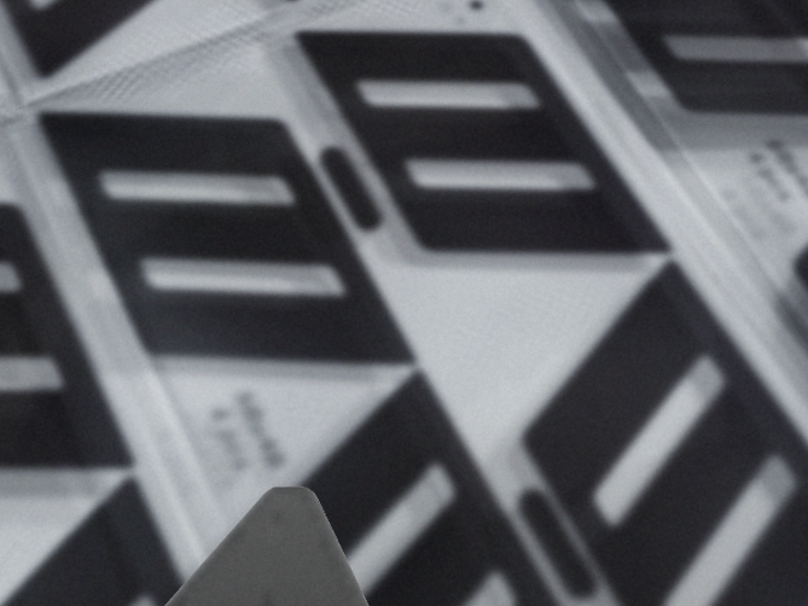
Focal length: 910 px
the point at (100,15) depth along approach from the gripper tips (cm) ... 17.0
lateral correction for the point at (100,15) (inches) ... left: 2.1
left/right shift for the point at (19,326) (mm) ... left: 62
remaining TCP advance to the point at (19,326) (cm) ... 9.8
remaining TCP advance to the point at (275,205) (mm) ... 125
